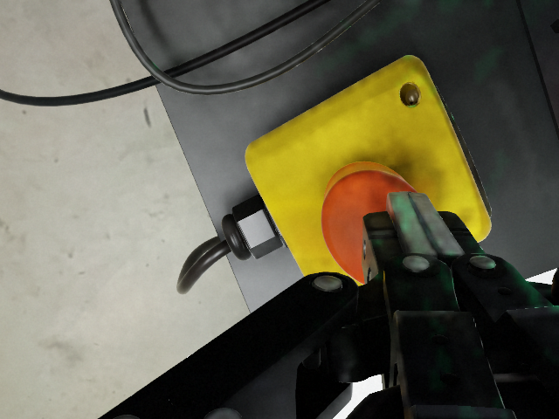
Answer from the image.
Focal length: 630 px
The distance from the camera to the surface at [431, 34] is 27.4 cm.
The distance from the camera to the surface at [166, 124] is 112.8 cm.
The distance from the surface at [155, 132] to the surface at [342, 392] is 105.2 cm.
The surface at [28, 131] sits 113.0 cm from the camera.
